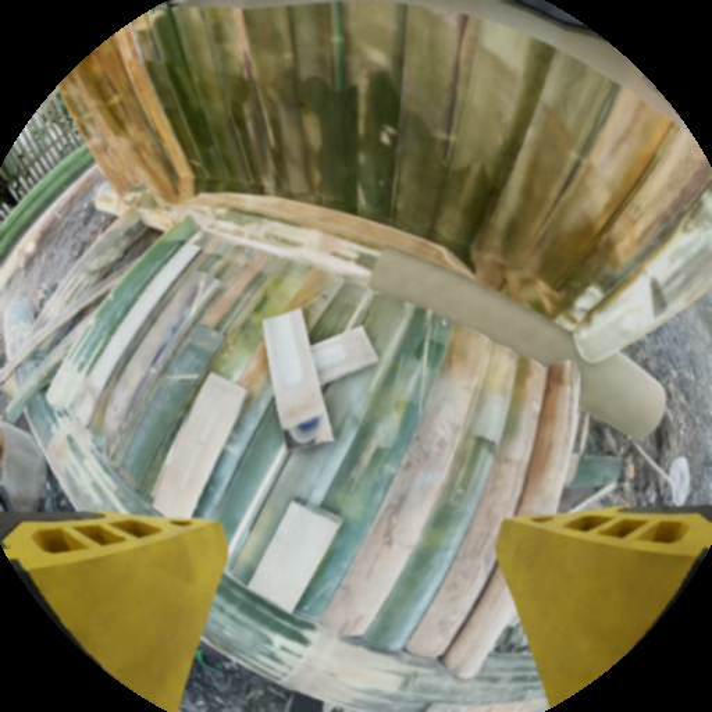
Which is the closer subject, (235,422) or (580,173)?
(580,173)

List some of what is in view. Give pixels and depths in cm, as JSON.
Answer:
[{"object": "pointed bamboo slat", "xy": [153, 360], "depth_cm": 28.3}, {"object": "pale bamboo offcut", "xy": [284, 580], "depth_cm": 19.9}, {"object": "bamboo scrap", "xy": [289, 390], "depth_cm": 27.2}, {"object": "long pale strip", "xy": [100, 376], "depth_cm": 27.2}]

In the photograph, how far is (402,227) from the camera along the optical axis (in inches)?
11.78

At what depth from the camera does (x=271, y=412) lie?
0.28 metres

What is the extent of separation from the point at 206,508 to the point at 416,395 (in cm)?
25.9

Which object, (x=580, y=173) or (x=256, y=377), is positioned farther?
(x=256, y=377)

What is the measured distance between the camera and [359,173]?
258mm

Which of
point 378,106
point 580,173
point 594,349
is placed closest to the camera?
point 580,173

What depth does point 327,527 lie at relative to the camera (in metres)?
0.22

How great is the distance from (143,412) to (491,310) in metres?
0.44

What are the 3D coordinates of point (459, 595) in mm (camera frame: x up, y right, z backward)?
(-243, 105, -193)

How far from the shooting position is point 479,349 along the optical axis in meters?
0.30

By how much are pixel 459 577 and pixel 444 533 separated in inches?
2.23

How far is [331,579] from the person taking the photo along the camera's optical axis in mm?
207

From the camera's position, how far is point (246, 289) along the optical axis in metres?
0.34

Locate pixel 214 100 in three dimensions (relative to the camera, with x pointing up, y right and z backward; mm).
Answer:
(315, -174, -206)

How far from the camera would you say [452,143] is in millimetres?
185

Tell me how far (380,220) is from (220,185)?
0.906 feet
